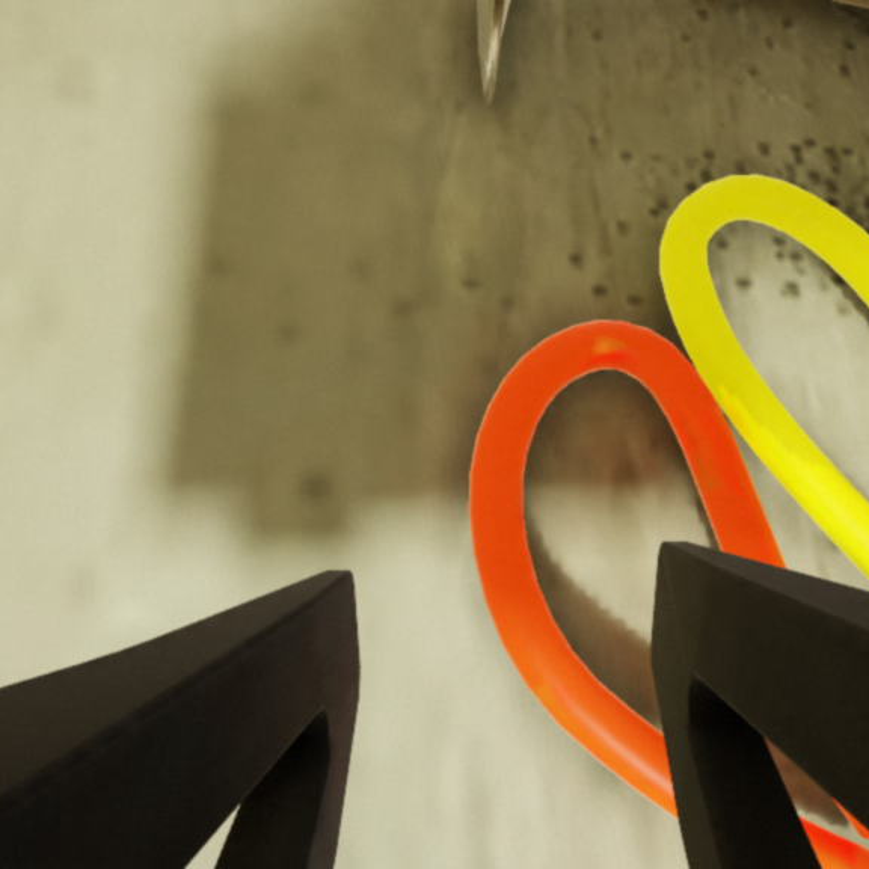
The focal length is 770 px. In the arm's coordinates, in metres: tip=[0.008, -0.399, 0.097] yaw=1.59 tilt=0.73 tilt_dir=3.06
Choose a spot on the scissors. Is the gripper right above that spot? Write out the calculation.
Scissors: pixel (729, 482)
Going straight down, the gripper lands at: (472, 662)
Gap right in the picture ≈ 0.042 m
Gap up in the picture ≈ 0.027 m
Picture right, in the arm's axes = (cos(yaw), sin(yaw)) = (cos(1.59), sin(1.59)) = (-0.019, 1.000)
Picture up, in the arm's axes = (-sin(yaw), cos(yaw)) = (-1.000, -0.019)
Move = gap right × picture right + gap up × picture up = 0.042 × (-0.019, 1.000) + 0.027 × (-1.000, -0.019) = (-0.028, 0.041) m
Target = tip + move = (0.008, -0.399) + (-0.028, 0.041) = (-0.020, -0.358) m
Distance to move = √((-0.028)² + 0.041²) = 0.050 m
Lined up (within 0.02 m)? 0.050 ≥ 0.02, so no
